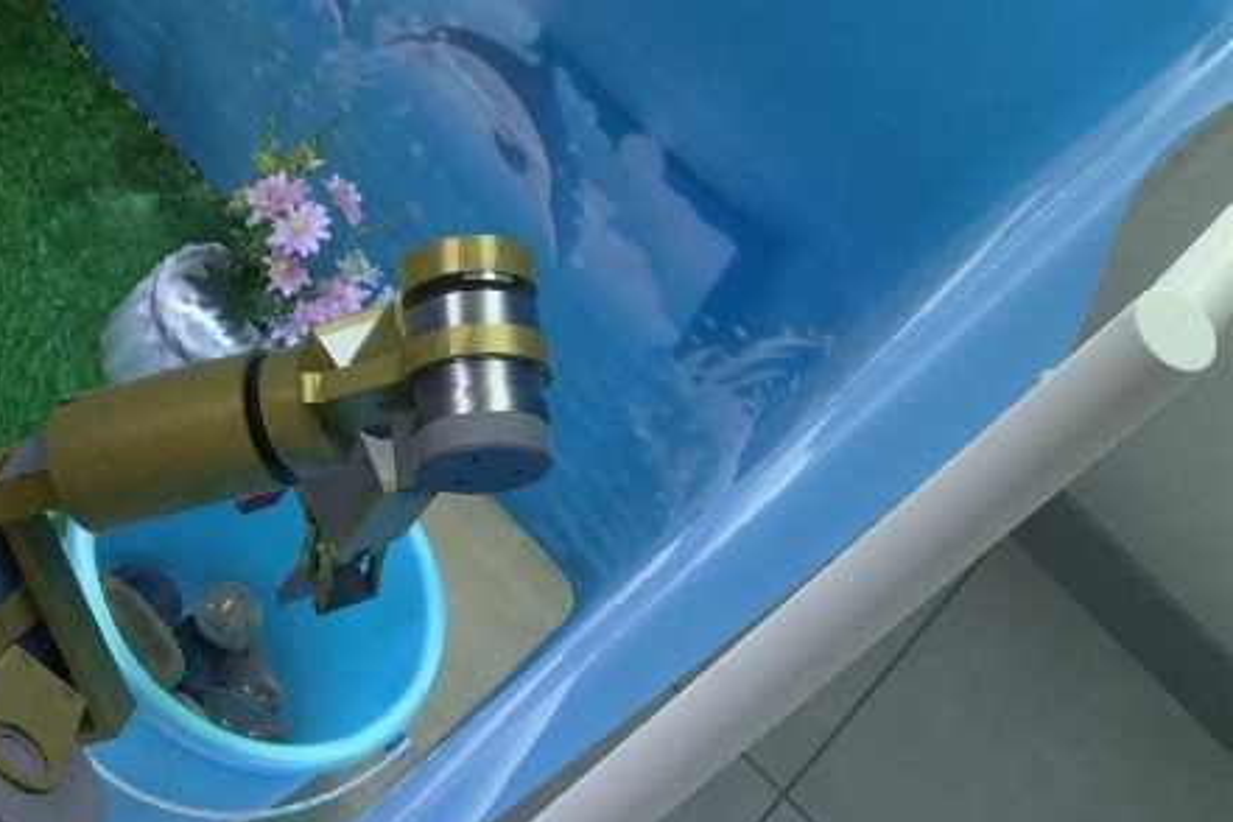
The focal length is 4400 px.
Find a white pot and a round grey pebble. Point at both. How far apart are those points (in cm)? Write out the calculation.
White pot: at (188, 320), depth ≈ 255.3 cm
Round grey pebble: at (230, 616), depth ≈ 247.3 cm
Gap across the image ≈ 17.3 cm
Depth gap = 255.3 − 247.3 = 8.0 cm
Straight-line distance = √(gap across the image² + depth gap²) = √(17.3² + 8.0²) = 19.1 cm
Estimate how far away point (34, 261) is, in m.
2.584
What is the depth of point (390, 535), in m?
2.196
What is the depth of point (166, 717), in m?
2.273
